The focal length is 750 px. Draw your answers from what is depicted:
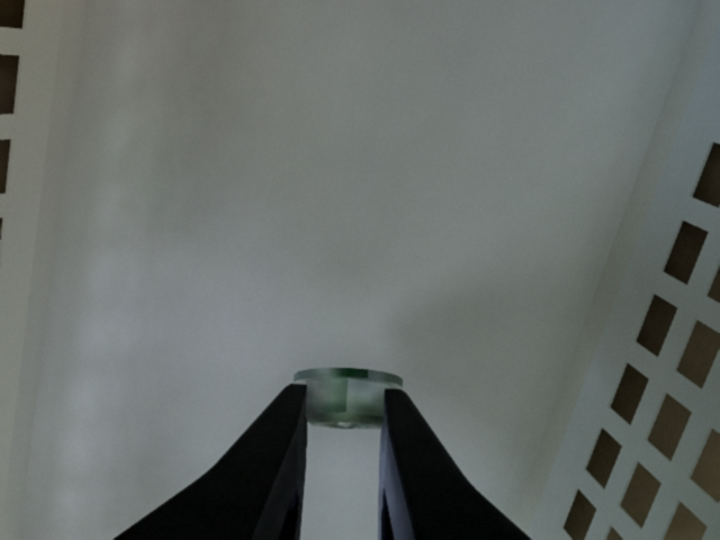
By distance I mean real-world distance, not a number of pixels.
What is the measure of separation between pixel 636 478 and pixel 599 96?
0.075m

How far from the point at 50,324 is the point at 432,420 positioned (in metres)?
0.072

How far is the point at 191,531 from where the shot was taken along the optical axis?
2.63 inches

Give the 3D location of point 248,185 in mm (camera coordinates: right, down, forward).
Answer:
(-19, -15, 128)

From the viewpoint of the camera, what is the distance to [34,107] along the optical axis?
11.4 cm

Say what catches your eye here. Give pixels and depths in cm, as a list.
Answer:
- nut (365, 399): 11.0 cm

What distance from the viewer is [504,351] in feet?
0.451

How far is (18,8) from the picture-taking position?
0.121m

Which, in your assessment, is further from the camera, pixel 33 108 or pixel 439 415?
pixel 439 415

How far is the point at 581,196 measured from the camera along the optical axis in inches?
5.06

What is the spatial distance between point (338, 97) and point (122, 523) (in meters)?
0.094

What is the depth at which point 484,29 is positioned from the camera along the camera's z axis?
4.73 inches

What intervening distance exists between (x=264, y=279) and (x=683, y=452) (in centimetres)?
7.3

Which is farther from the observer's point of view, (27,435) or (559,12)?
(27,435)

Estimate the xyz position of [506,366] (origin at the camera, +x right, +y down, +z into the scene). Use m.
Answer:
(0.027, 0.018, 0.138)

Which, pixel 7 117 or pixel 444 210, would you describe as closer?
pixel 7 117

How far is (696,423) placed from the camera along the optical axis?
0.108 metres

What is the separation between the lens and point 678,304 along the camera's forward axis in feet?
0.372
